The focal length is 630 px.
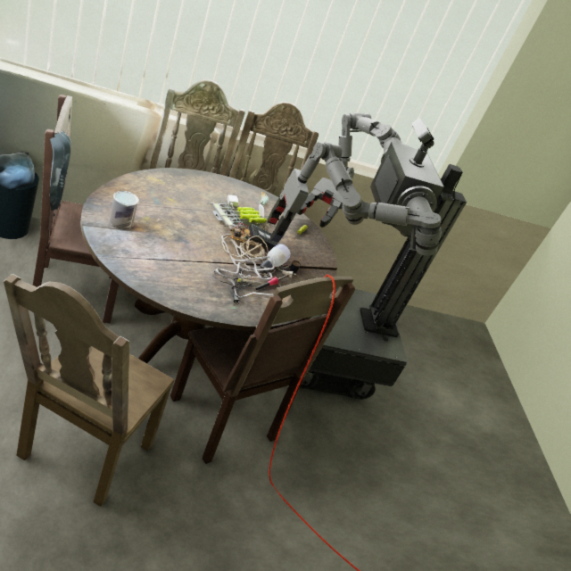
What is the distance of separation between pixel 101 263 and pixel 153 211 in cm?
46.3

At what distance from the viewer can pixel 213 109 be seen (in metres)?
3.280

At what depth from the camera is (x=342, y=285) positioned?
7.983ft

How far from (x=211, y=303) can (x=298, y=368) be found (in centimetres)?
53.0

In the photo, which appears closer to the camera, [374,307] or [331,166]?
[331,166]

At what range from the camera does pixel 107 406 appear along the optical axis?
2167 millimetres

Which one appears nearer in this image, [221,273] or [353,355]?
[221,273]

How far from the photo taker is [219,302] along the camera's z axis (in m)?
2.489

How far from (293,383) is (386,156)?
3.606ft

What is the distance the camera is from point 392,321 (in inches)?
127.72

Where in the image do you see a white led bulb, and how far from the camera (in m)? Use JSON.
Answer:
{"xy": [281, 252], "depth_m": 2.745}

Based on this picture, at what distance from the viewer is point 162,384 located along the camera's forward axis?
2486 millimetres

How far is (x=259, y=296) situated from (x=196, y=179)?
34.40 inches

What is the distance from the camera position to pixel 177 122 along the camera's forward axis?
3301mm

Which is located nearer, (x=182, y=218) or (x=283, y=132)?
(x=182, y=218)

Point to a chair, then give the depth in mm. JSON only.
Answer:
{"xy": [93, 376], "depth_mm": 2087}

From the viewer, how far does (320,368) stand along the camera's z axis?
312.4 centimetres

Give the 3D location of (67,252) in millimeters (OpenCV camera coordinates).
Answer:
(-1017, -156, 2923)

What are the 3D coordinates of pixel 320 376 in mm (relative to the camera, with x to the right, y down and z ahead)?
(193, 495, 3431)
